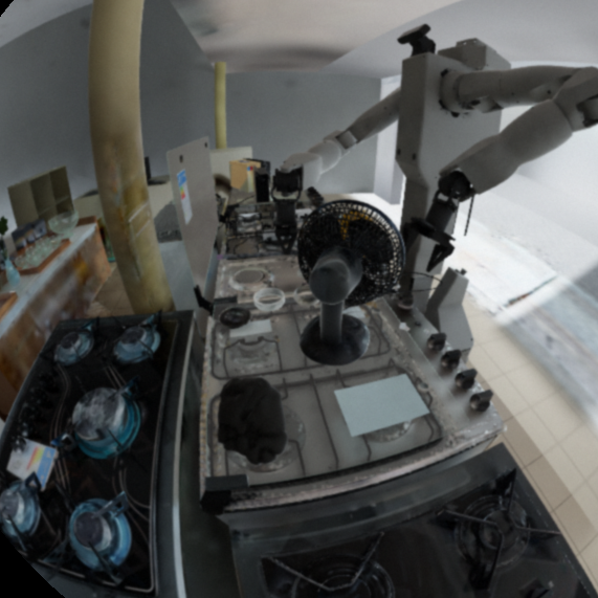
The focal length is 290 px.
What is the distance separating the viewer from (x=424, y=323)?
2.236ft

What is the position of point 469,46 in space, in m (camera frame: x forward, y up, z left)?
(0.599, 0.866, -0.561)

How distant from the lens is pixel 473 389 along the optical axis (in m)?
0.50

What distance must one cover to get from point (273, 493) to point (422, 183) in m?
1.03

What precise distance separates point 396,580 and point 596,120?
0.89 m

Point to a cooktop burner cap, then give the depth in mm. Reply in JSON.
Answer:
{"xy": [357, 594], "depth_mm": 227}

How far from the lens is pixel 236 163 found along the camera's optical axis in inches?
60.95

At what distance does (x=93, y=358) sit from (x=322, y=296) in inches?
23.89

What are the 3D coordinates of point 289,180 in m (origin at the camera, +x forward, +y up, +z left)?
(0.766, 0.328, 0.032)

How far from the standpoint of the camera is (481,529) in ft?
0.90

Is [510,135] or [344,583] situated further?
[510,135]

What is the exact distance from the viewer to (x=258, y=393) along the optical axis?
43.8cm

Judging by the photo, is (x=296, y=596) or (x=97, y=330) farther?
(x=97, y=330)

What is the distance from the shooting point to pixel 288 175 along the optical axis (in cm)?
76.3

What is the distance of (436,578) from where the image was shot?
0.24m

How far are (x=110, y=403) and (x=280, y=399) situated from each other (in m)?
0.34

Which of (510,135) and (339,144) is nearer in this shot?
(510,135)

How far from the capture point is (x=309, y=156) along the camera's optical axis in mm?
822

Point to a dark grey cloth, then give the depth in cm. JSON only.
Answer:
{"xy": [253, 429], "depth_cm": 38.0}

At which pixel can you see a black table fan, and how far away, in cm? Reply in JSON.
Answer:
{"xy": [340, 338], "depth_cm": 53.4}
